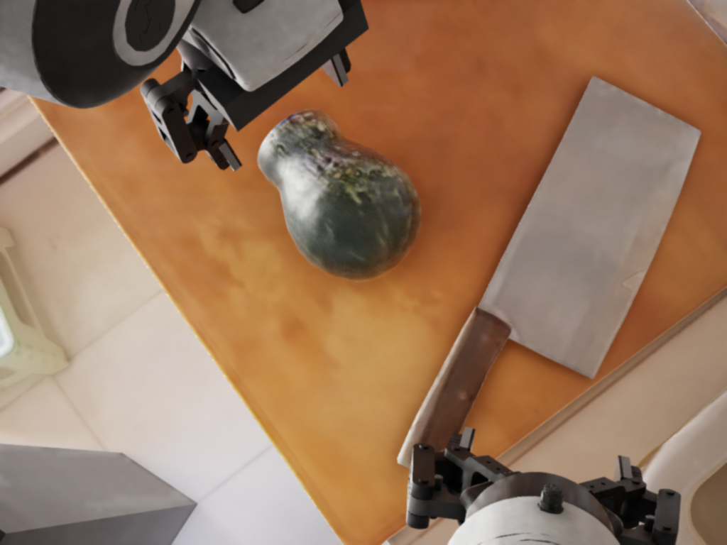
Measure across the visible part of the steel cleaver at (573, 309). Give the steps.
Real size ≈ 10.3 cm
Opposite edges: (496, 269), (617, 332)
Size in the image = √((617 − 496)² + (332 − 269)²) = 136 px
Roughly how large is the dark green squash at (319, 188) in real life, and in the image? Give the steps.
Real size ≈ 13.4 cm
Opposite edges: (260, 146), (408, 253)
Size in the image = √((408 − 260)² + (253 − 146)²) = 183 px
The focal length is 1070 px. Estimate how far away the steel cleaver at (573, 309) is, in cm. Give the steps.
Depth = focal length × real size ÷ size in the image = 1070 × 10.3 ÷ 136 = 81.0 cm
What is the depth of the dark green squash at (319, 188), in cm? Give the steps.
Depth = focal length × real size ÷ size in the image = 1070 × 13.4 ÷ 183 = 78.3 cm
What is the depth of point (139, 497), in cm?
133.8
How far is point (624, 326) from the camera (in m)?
0.804
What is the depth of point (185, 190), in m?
0.833
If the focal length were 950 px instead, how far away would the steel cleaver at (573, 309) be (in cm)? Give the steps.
Depth = focal length × real size ÷ size in the image = 950 × 10.3 ÷ 136 = 71.9 cm
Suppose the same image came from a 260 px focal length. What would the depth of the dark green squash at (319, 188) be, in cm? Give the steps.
Depth = focal length × real size ÷ size in the image = 260 × 13.4 ÷ 183 = 19.0 cm
